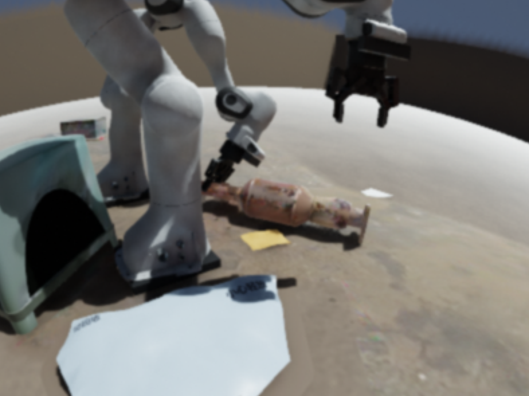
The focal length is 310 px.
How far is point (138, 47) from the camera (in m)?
0.44
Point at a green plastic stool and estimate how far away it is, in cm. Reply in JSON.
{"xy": [49, 199], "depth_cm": 52.3}
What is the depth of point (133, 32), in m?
0.42
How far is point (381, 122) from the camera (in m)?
0.52
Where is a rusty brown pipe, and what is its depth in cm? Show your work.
Pixel: (250, 198)
Edge pixels: (210, 186), (367, 222)
Span in pixels = sqrt((367 - 210)^2 + (222 - 186)^2) = 161 px
Physical span ≈ 46.1 cm
Depth = focal length * physical span / span in pixels = 310 * 46.1 / 161 = 88.8 cm
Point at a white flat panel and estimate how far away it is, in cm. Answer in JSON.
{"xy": [151, 369], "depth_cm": 39.3}
